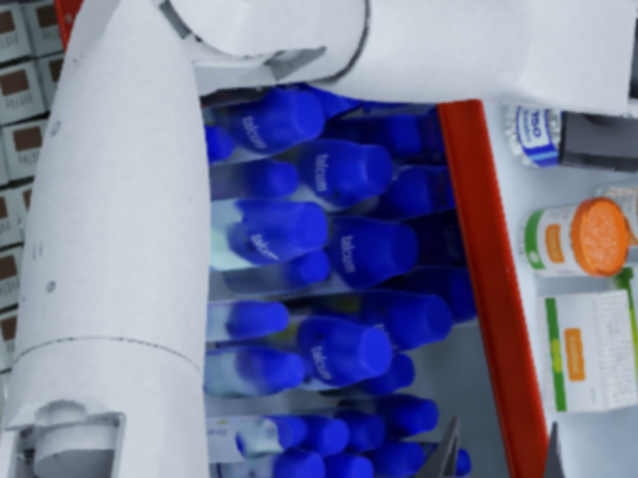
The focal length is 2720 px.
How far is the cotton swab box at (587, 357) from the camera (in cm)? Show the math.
True size ≈ 10.2 cm
Edges: (581, 293), (593, 412)
Size in the image = sqrt((593 - 581)^2 + (412 - 293)^2) = 120 px
Distance from the camera = focal length * true size / size in the image = 2720 * 10.2 / 120 = 231.2 cm
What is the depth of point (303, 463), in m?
2.418
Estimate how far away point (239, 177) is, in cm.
245.1
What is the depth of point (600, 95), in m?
1.999
